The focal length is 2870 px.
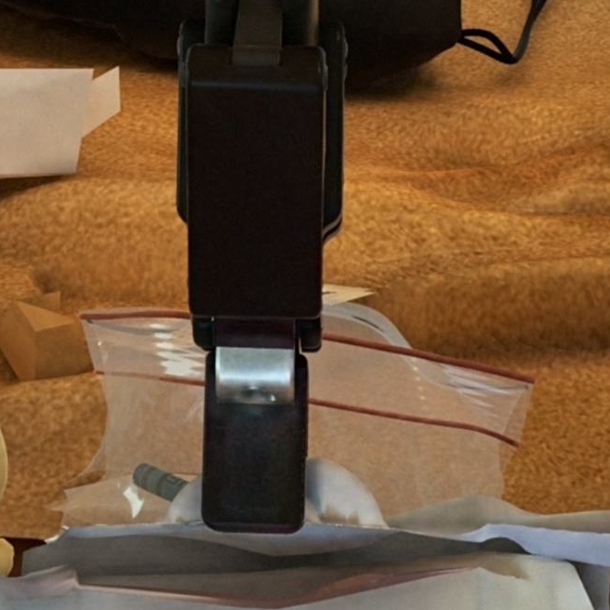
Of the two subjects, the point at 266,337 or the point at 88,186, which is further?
the point at 88,186

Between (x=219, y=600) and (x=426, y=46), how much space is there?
1.815ft

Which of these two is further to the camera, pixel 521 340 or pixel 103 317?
pixel 521 340

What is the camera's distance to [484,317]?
97.1 centimetres

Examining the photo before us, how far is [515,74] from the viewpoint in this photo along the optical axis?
3.904ft

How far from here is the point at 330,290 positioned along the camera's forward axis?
97.5cm

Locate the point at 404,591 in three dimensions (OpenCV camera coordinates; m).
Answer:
(0.022, 0.065, 0.648)

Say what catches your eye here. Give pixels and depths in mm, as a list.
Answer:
- white long box [19, 138]: 1034 mm

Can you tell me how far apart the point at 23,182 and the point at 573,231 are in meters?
0.215

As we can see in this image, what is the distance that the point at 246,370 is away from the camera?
59.5cm

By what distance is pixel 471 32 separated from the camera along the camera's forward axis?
3.817 ft

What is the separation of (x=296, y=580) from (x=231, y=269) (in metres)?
0.097

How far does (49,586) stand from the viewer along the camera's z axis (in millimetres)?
618

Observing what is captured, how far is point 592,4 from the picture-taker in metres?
1.277

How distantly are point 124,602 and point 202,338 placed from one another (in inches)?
2.95

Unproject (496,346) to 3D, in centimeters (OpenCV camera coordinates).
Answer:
(6.5, 1.4, 97.3)

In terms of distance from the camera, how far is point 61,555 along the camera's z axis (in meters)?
0.656
